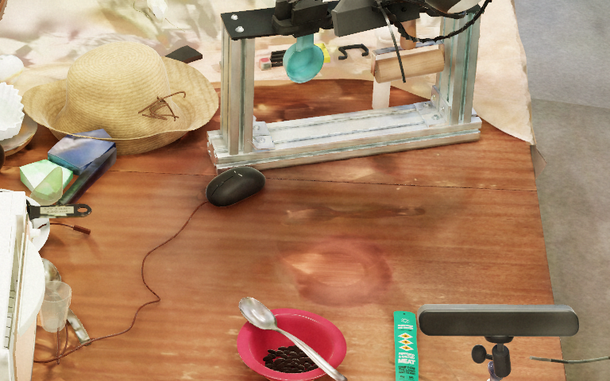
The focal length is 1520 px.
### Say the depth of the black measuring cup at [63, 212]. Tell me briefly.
234 cm.

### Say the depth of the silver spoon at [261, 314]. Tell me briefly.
218 cm.

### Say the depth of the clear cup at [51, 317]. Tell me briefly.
218 cm.

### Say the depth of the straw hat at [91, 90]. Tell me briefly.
255 cm.

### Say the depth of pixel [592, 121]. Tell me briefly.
412 cm.

